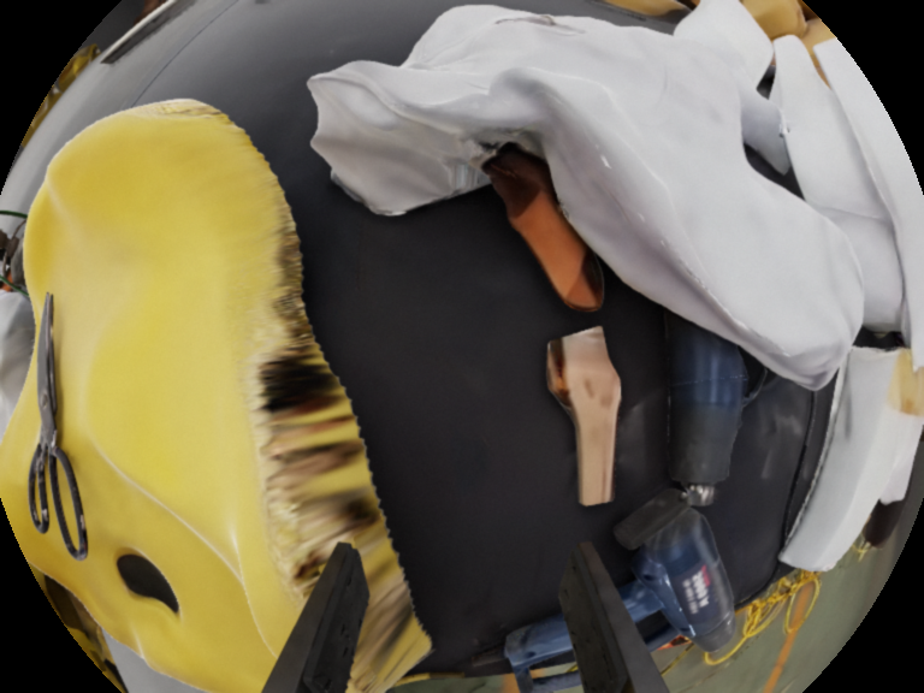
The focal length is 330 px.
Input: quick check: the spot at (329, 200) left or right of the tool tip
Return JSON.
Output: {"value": "left"}
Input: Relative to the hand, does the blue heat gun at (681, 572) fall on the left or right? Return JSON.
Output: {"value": "right"}
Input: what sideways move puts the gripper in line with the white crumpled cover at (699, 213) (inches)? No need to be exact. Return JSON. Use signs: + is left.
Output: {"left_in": -9}
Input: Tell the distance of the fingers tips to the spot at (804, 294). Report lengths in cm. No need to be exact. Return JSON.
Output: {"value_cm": 35}
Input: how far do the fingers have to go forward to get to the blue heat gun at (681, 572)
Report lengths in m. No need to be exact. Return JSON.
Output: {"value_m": 0.08}
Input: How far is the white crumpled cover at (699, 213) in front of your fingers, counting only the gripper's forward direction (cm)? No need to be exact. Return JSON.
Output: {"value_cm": 19}
